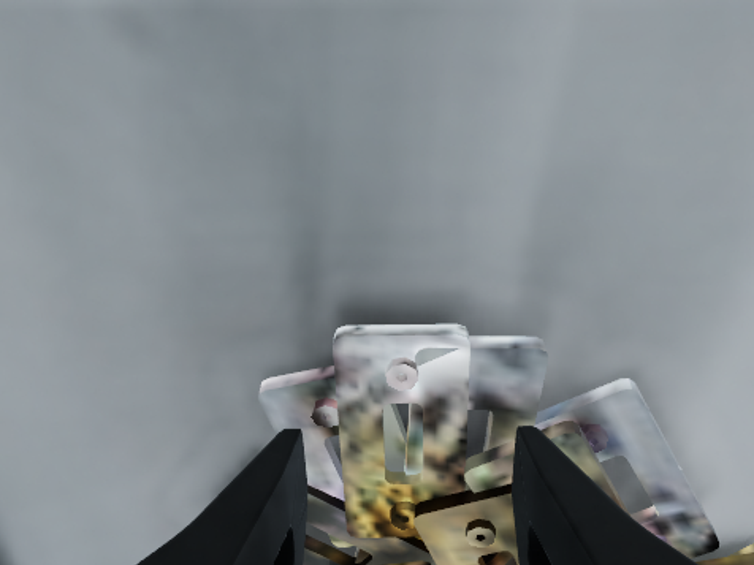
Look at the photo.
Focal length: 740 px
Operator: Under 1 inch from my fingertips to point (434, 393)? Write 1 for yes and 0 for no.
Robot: 1
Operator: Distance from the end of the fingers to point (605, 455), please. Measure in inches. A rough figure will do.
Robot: About 2 inches.
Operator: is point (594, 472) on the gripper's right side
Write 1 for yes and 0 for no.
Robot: 1
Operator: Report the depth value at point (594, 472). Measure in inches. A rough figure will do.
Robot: I'd estimate 5 inches.
